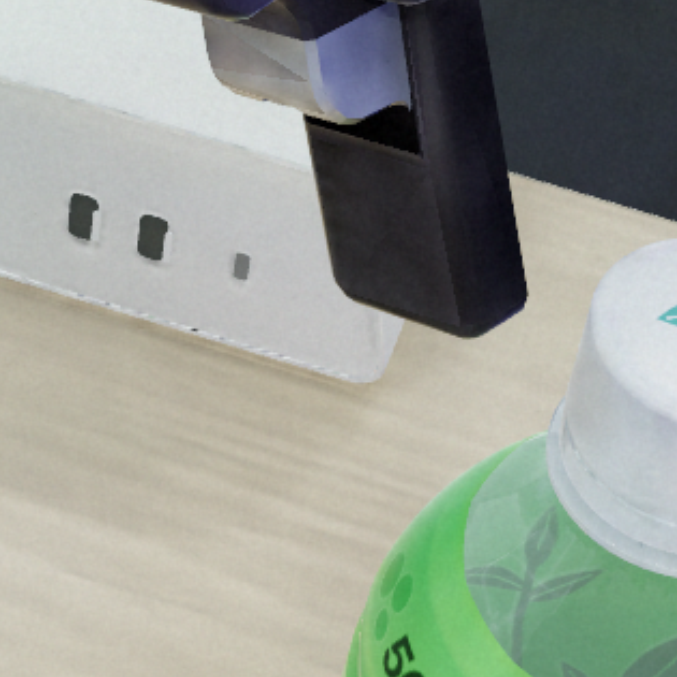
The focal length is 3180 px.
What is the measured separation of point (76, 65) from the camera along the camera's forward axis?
0.581 m

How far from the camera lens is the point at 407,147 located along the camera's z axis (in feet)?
1.037

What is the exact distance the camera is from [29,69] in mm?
579

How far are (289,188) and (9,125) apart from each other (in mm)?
54

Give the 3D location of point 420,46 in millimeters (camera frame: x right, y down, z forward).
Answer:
(8, -27, 296)

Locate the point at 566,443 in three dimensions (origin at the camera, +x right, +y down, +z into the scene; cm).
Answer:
(2.5, 1.2, 35.3)

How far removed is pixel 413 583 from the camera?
0.375 m

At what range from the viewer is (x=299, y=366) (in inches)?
23.95

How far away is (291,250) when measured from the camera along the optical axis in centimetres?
58.7

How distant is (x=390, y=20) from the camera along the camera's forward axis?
294mm

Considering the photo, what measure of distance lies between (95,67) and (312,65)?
29.6 centimetres

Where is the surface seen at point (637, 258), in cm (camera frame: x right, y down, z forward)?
(3.3, -0.9, 34.8)

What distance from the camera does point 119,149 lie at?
0.582m

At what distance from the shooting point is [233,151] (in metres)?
0.574
